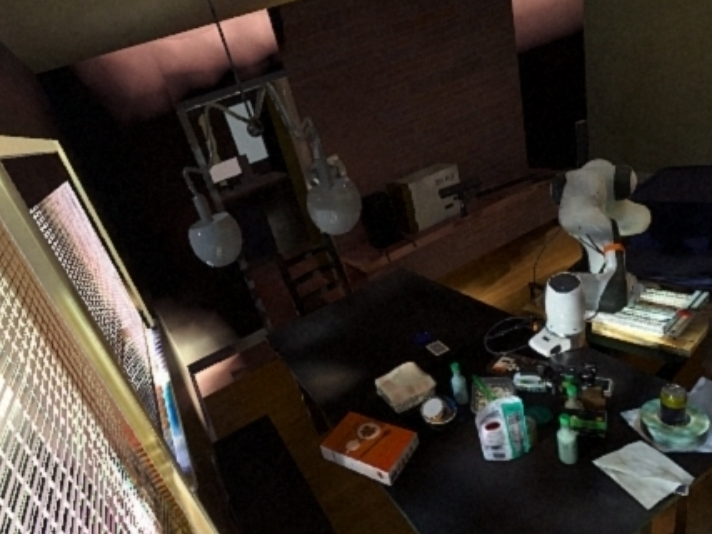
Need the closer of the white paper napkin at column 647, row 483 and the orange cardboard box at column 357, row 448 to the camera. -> white paper napkin
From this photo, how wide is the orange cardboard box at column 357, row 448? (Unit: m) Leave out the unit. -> 0.20
